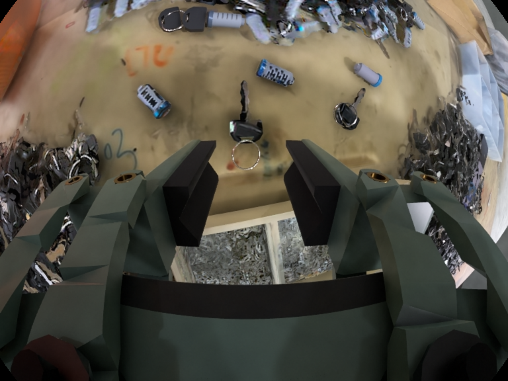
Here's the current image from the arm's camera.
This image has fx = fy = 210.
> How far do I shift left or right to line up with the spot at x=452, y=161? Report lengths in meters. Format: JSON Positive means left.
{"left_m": -0.292}
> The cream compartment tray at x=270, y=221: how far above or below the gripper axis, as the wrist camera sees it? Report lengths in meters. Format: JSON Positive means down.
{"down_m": 0.055}
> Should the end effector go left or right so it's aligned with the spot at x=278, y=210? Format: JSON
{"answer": "right"}
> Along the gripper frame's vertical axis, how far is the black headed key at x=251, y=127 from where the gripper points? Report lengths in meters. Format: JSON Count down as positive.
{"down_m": -0.004}
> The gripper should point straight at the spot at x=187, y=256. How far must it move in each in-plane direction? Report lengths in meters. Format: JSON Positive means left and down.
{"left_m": 0.057, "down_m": 0.099}
